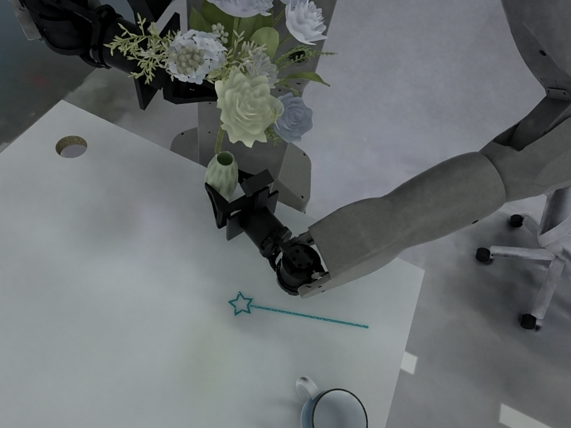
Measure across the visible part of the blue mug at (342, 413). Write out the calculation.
Physical size ≈ 8.8 cm
Edges: (301, 413), (366, 413)
Apparent size = 366 − 301 = 65 px
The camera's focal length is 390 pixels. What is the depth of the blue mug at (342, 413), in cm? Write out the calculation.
Distance = focal length × physical size / apparent size = 390 × 8.8 / 65 = 52.8 cm
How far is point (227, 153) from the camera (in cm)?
64.3
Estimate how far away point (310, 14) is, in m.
0.355
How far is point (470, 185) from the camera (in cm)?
53.8
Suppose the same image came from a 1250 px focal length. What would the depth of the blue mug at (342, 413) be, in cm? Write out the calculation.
Distance = focal length × physical size / apparent size = 1250 × 8.8 / 65 = 169.2 cm
